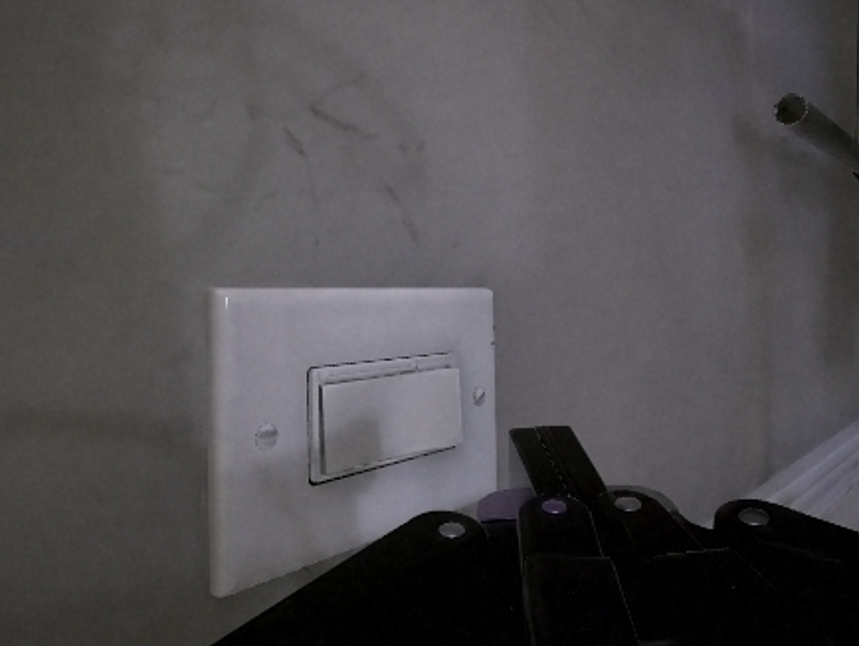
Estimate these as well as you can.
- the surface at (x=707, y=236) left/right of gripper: right
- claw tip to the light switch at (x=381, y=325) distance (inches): 3
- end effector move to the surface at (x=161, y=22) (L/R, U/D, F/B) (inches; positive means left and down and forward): [4, -4, 1]
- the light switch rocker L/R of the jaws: left
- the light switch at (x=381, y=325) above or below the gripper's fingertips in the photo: above
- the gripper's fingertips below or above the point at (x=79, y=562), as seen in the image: above
